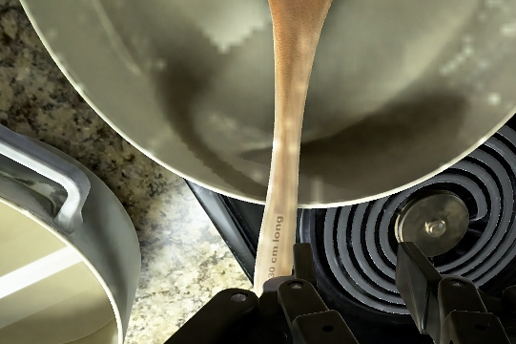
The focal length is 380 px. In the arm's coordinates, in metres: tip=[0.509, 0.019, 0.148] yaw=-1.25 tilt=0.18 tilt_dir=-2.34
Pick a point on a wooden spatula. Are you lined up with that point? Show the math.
Wooden spatula: pixel (293, 49)
Spot straight below the gripper: (322, 188)
Gap right in the image ≈ -0.017 m
Gap up in the image ≈ 0.082 m
Image right, in the arm's axes = (cos(yaw), sin(yaw)) = (cos(-1.25), sin(-1.25)) = (0.315, -0.949)
Image up, in the arm's axes = (-sin(yaw), cos(yaw)) = (0.949, 0.315)
Move = gap right · image right + gap up · image up = -0.017 · (0.315, -0.949) + 0.082 · (0.949, 0.315) = (0.072, 0.042) m
Target = tip + move = (0.509, 0.019) + (0.072, 0.042) = (0.581, 0.061) m
Distance to move = √(0.072² + 0.042²) = 0.083 m
Lined up (within 0.02 m)? 0.083 ≥ 0.02, so no
